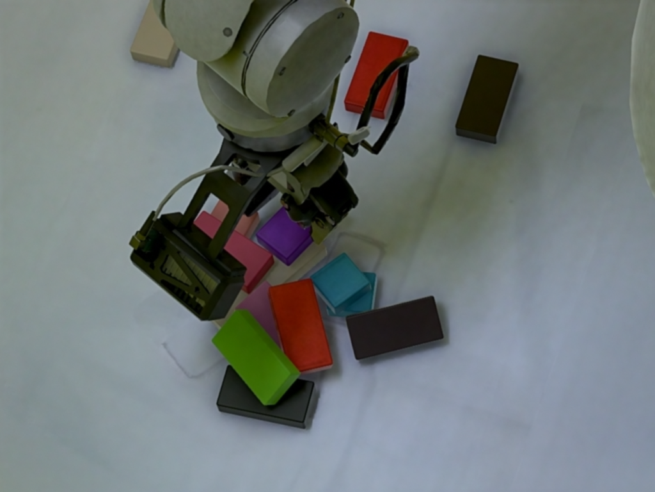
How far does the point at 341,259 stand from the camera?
4.742 feet

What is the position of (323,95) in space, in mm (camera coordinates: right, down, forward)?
(-2, -87, 1268)

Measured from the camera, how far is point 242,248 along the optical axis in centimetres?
145.5

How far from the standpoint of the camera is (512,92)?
1511mm

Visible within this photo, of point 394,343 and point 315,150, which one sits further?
point 394,343

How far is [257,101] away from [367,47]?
333 mm

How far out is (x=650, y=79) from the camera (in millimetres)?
913

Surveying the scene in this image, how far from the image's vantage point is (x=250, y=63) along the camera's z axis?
3.916ft

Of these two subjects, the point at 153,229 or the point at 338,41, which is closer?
the point at 338,41

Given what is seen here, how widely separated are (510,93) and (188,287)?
30.7cm

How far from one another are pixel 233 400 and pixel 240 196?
6.92 inches

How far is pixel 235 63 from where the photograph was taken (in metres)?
1.200

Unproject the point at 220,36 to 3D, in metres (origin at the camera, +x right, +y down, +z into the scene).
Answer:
(-0.058, -0.113, 1.182)

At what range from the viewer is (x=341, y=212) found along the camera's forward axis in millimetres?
1373

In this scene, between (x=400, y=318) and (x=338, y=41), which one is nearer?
(x=338, y=41)

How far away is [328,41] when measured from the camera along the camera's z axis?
1.204 meters

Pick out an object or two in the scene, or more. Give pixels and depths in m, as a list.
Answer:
- red block (311, 358): 1.418 m
- green block (261, 352): 1.409 m
- teal block (345, 289): 1.436 m
- dark brown block (483, 116): 1.495 m

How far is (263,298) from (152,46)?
221mm
